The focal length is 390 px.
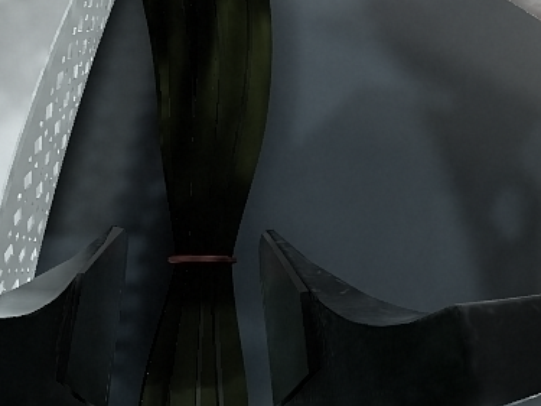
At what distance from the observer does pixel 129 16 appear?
6.72 inches

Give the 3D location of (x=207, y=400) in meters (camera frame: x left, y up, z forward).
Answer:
(0.022, -0.075, 0.136)

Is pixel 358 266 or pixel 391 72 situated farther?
pixel 391 72

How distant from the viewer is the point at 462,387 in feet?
0.119

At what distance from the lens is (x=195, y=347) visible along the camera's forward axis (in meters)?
0.138

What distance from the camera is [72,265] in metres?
0.096

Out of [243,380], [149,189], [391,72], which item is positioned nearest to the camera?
[243,380]

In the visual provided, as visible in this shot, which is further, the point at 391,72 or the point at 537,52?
the point at 537,52

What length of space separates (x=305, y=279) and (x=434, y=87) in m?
0.154

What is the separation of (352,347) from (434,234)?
136 millimetres

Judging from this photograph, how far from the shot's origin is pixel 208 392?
13.6 centimetres

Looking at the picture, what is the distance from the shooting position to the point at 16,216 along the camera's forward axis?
144 mm

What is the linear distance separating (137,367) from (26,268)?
0.062 m

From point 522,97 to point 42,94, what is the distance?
26.0cm

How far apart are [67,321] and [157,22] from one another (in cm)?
14.0

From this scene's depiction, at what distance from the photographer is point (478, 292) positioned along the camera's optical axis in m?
0.185

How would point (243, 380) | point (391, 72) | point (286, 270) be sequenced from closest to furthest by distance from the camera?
point (286, 270) → point (243, 380) → point (391, 72)

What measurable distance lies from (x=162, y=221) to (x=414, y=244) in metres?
0.117

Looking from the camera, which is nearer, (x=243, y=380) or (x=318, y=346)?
(x=318, y=346)

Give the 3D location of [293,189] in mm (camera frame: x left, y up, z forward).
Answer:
(-10, 6, 173)

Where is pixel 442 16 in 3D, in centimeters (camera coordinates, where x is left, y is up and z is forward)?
(-10.9, 11.2, 21.0)

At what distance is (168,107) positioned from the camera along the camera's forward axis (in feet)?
0.520

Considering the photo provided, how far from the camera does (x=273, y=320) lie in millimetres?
124
